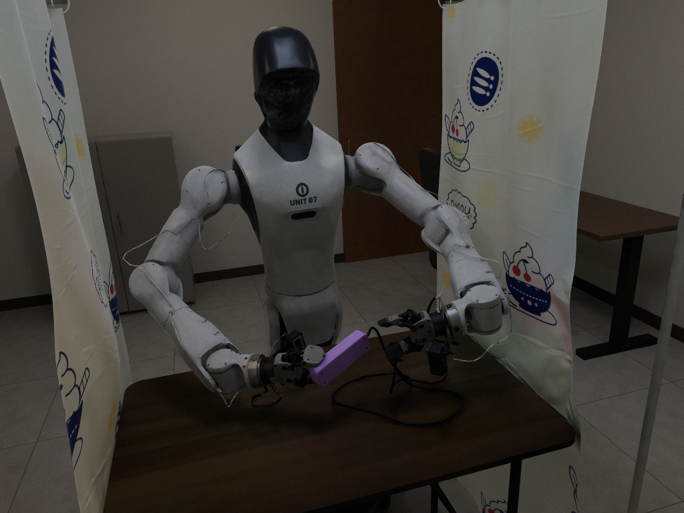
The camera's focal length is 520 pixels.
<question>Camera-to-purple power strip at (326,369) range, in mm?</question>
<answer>1146 mm</answer>
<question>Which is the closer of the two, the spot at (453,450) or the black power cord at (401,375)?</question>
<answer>the spot at (453,450)</answer>
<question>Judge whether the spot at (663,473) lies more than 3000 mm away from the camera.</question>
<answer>no</answer>
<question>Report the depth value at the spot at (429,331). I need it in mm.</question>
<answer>1188 mm</answer>
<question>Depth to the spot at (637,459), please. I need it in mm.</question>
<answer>1107 mm</answer>
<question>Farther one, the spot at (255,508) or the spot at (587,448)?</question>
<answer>the spot at (587,448)</answer>
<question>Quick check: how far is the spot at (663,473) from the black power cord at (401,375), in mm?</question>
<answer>1421 mm</answer>
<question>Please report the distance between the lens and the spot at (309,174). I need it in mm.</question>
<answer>1367 mm</answer>
